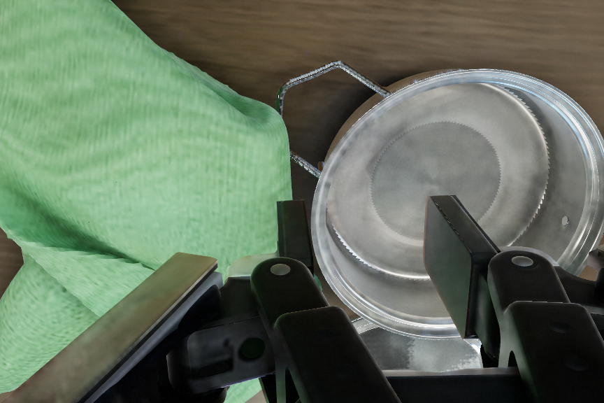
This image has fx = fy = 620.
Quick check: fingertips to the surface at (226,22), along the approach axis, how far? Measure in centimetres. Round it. Still 6 cm.
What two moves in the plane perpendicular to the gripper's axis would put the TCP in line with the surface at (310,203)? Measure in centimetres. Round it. It's 1 cm left and 2 cm down in the gripper's frame.
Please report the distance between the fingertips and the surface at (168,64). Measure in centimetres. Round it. The surface at (168,64) is 7 cm away.
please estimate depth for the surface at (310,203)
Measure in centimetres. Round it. I'd say 24 cm.
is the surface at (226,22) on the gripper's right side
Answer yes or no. no
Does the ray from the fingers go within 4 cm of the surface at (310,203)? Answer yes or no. yes
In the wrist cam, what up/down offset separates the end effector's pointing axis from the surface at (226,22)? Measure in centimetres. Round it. Shift 5 cm up to line up.
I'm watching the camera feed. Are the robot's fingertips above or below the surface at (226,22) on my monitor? In the image, the robot's fingertips are below the surface at (226,22).
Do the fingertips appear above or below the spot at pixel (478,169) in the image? In the image, the fingertips are below the spot at pixel (478,169).
